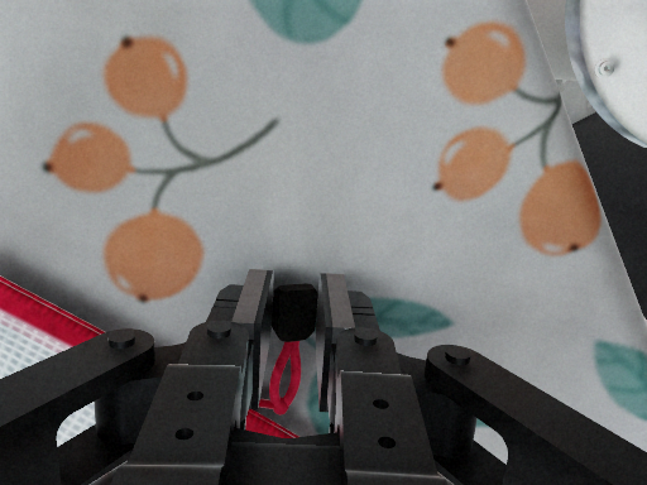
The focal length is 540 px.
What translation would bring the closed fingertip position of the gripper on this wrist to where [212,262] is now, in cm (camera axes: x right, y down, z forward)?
(-2.5, -1.4, 0.9)

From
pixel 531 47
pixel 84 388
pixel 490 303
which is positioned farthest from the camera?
pixel 490 303

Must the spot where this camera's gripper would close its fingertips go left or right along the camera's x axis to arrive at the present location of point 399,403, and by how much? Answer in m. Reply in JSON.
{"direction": "right", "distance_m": 0.020}

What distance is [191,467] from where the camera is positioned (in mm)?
65

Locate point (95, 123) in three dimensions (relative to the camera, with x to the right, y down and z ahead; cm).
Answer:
(-6.2, -3.2, 14.7)

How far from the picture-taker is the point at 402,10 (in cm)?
14.0

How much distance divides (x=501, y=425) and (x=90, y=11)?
13.4cm

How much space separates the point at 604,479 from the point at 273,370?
4.08 inches

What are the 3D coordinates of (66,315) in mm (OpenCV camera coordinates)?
(-71, 20, 150)

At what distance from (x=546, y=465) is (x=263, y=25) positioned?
0.384 ft

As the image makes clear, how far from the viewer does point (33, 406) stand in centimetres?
8.5

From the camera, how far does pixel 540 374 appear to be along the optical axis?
175mm

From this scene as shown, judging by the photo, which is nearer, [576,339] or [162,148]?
[162,148]

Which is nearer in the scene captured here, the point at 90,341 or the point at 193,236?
the point at 90,341

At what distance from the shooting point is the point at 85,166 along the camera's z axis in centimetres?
15.1

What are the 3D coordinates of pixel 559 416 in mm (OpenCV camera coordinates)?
(40, 30, 93)

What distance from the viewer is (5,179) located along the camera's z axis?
0.496 ft

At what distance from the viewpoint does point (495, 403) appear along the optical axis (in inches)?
3.74

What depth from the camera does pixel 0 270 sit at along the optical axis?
0.16 meters

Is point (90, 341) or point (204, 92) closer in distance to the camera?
point (90, 341)

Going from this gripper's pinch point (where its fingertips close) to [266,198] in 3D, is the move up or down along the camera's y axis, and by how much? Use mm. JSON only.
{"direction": "up", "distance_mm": 32}

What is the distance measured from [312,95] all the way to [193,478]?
10.7 cm

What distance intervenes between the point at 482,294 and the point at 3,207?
0.465 feet

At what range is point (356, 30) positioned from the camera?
0.462 feet

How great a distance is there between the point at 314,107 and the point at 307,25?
2.1 centimetres

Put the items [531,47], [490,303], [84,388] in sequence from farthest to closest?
1. [490,303]
2. [531,47]
3. [84,388]

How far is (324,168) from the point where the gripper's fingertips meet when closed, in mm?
41
